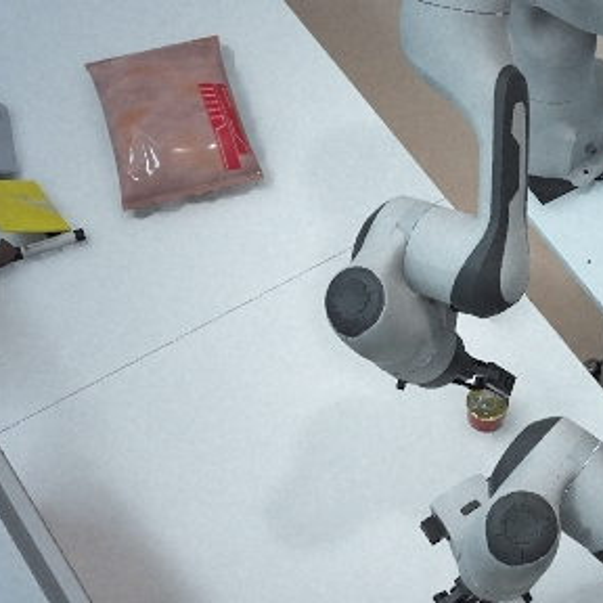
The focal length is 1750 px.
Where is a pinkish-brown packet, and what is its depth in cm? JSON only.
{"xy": [206, 149], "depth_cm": 232.7}
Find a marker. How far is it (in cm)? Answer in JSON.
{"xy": [70, 237], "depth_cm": 229.2}
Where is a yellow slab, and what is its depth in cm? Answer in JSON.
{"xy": [17, 214], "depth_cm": 227.6}
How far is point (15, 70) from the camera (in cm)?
247.0
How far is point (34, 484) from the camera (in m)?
2.106
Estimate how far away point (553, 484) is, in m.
1.675
